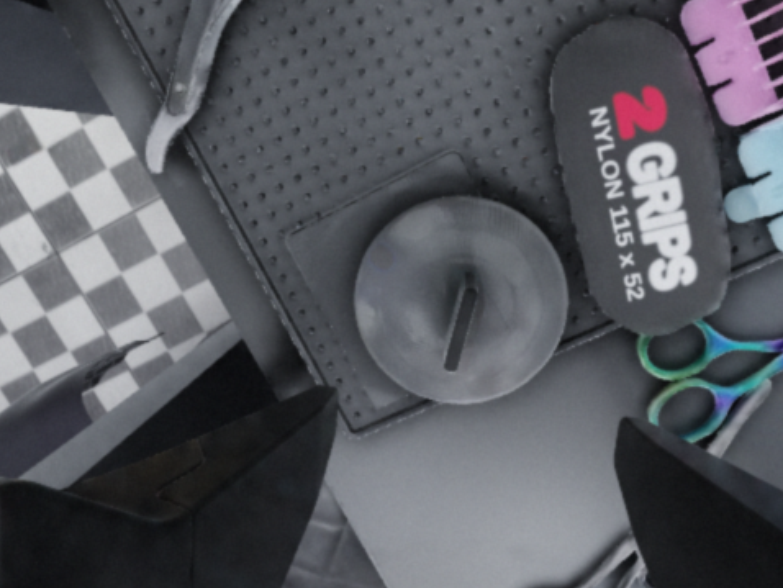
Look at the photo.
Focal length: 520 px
narrower than 38 mm, the grey round scalp brush @ (433, 323)? Answer: No.
Give an estimate of the distance between the grey round scalp brush @ (433, 323) and the pink clipper guard @ (760, 97). (Unit: millimeters) Answer: 137
